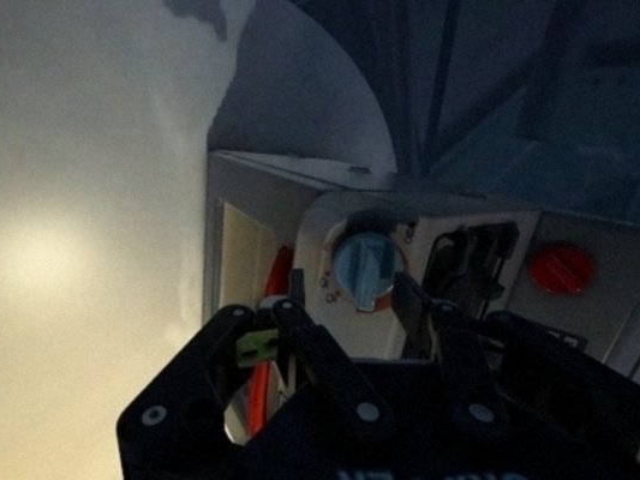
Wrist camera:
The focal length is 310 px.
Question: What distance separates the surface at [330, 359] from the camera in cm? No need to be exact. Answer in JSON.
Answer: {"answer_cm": 8}

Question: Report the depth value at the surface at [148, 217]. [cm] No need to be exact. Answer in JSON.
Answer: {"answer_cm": 42}

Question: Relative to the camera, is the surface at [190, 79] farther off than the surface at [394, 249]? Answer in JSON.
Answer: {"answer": true}

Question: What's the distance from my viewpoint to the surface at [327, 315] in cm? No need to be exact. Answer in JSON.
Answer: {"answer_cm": 20}

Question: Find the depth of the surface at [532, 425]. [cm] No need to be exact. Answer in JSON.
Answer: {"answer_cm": 8}

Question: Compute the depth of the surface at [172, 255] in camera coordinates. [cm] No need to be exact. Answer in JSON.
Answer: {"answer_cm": 45}

